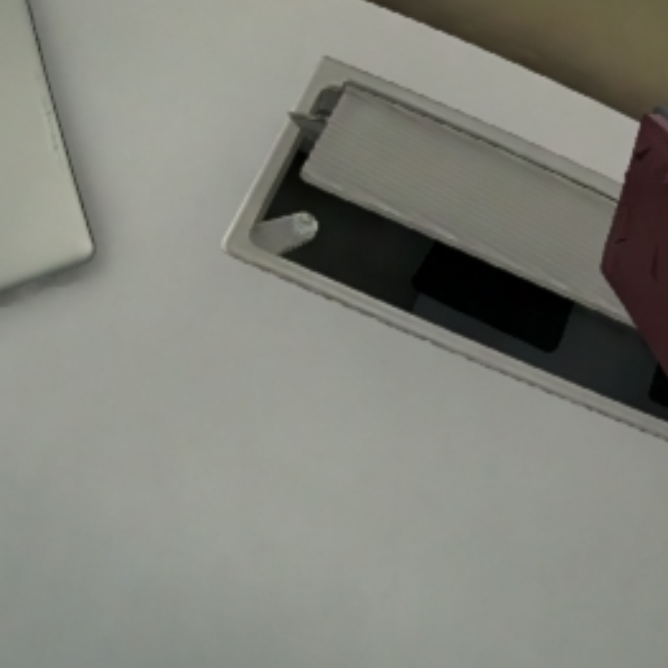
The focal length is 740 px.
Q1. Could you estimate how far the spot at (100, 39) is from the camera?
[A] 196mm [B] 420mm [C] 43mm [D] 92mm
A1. B

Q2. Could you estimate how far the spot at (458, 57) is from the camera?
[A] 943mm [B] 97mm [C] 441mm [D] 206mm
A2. C

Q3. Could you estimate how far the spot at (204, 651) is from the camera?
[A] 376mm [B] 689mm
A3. A

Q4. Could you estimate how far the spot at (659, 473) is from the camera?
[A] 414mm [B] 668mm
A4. A

